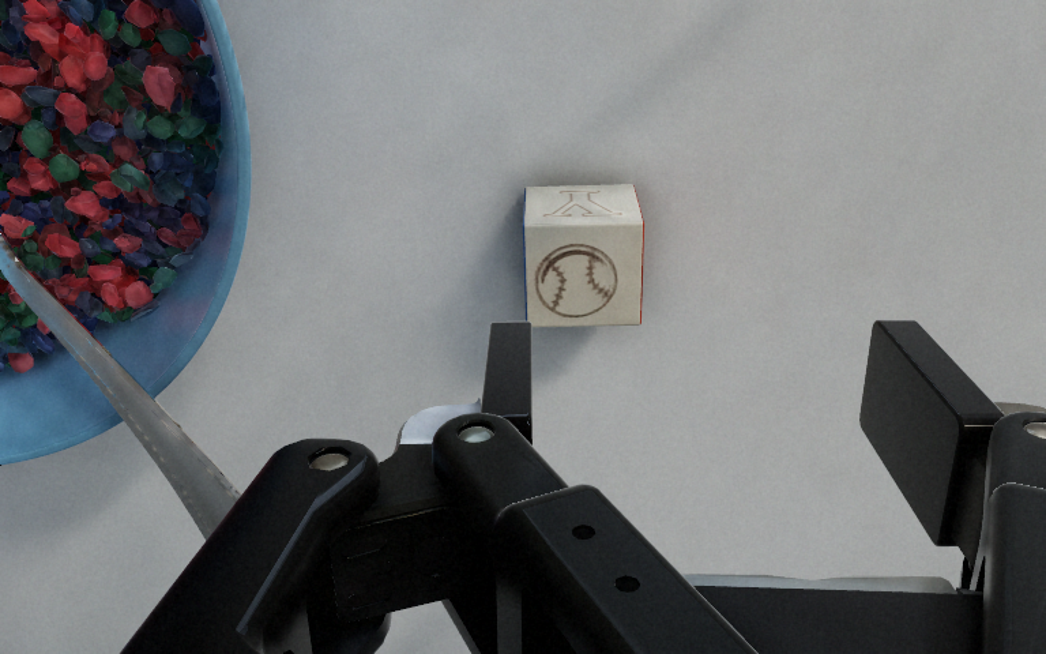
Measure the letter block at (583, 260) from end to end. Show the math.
True size ≈ 4.0 cm
Endpoints: (583, 185), (583, 326)
Size in the image = 326 - 185 = 141 px
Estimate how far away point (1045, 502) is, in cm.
10.0
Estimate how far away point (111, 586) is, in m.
0.337
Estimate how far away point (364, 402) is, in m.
0.299
